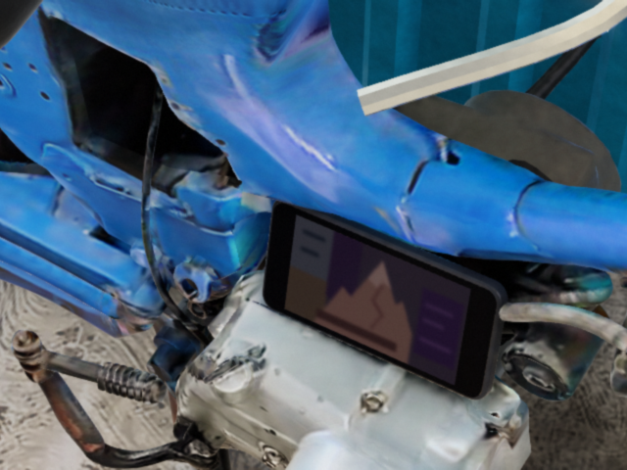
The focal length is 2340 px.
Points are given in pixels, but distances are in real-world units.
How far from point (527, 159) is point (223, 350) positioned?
218 millimetres

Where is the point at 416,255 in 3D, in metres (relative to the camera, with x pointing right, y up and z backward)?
(0.056, -0.011, -1.280)

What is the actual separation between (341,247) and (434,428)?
0.371ft

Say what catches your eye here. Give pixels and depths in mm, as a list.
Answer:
- black smartphone (444,337): 1287 mm

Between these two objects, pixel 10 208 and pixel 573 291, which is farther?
pixel 10 208

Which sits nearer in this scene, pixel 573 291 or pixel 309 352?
pixel 573 291

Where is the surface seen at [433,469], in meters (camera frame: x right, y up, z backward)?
(0.066, -0.130, -1.294)

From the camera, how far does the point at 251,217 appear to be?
1357 mm

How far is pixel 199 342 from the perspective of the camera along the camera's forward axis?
1.48 meters

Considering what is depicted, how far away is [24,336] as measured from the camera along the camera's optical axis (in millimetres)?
1291

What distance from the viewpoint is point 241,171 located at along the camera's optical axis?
1.30 metres

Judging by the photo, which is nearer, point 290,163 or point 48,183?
point 290,163

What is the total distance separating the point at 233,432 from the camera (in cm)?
138.9

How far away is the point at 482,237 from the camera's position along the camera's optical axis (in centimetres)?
124.7

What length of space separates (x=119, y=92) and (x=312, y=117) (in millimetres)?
163

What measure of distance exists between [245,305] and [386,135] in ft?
0.49

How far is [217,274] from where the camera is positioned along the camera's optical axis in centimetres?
139.3

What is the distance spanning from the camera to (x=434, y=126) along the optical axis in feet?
4.71
